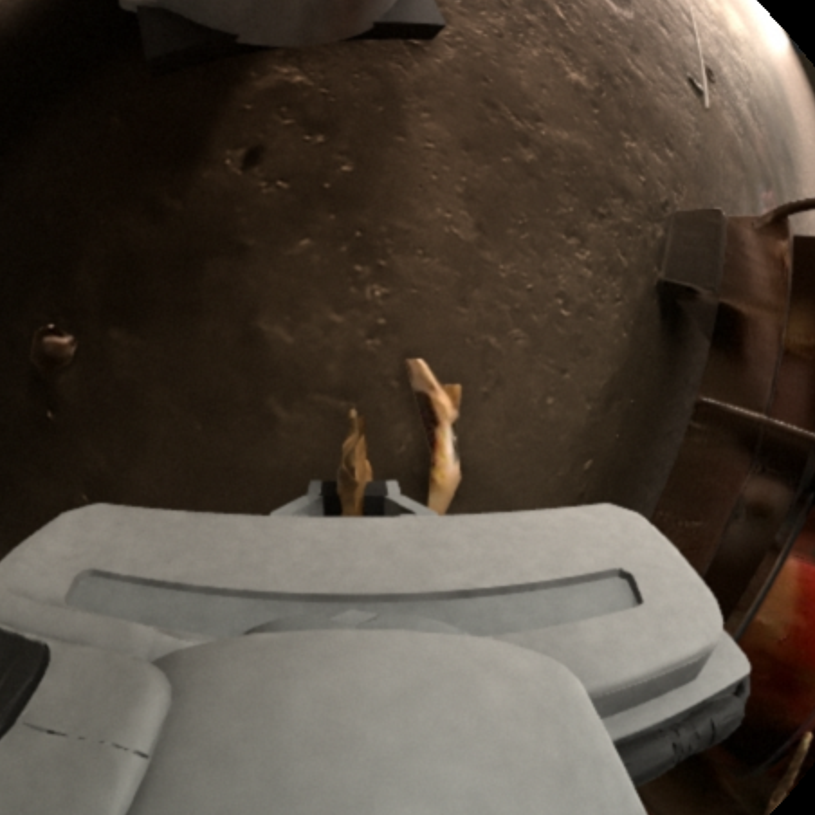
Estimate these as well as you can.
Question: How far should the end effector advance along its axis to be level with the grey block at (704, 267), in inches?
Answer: 3.8 in

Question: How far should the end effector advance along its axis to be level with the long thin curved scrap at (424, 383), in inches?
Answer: 2.3 in

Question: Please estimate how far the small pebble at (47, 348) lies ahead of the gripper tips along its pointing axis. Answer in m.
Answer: 0.006 m

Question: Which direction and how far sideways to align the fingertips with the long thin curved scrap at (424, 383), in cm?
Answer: Right by 3.9 cm

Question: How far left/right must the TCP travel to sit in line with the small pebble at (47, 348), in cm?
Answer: Left by 15.6 cm

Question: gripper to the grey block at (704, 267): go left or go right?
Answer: Right

